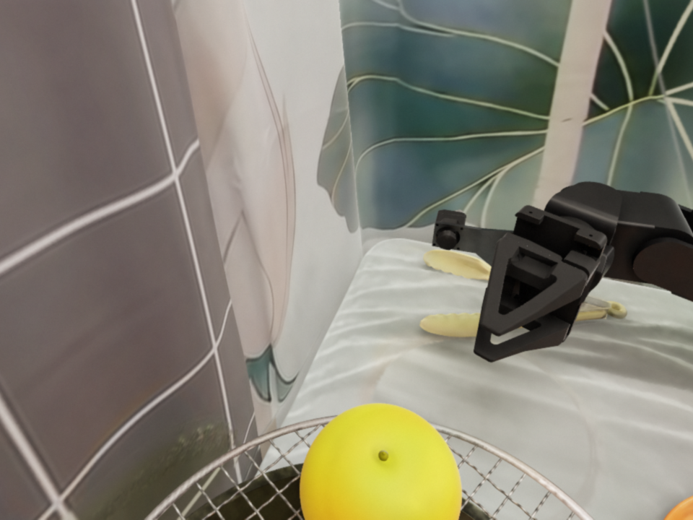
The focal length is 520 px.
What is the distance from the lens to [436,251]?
2.179ft

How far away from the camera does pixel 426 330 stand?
57.8 cm

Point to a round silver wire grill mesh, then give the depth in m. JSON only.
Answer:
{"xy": [171, 496], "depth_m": 0.261}

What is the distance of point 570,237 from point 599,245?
2.4 centimetres

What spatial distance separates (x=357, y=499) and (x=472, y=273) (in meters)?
0.489

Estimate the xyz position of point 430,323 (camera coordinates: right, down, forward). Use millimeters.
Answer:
(94, 71, 572)

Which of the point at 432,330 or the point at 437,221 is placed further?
the point at 432,330

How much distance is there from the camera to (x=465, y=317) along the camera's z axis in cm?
56.6

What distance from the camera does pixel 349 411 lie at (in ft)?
0.815

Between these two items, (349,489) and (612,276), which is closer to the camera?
(349,489)

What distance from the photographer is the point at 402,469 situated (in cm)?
21.9

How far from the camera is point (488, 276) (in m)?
0.660

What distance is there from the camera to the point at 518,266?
14.71 inches

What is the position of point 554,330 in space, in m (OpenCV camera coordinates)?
(0.153, 0.052, 0.378)

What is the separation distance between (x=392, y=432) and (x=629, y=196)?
1.119ft

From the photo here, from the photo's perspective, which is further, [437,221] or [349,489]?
[437,221]

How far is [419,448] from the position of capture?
0.228 metres

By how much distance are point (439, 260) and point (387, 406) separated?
443 mm
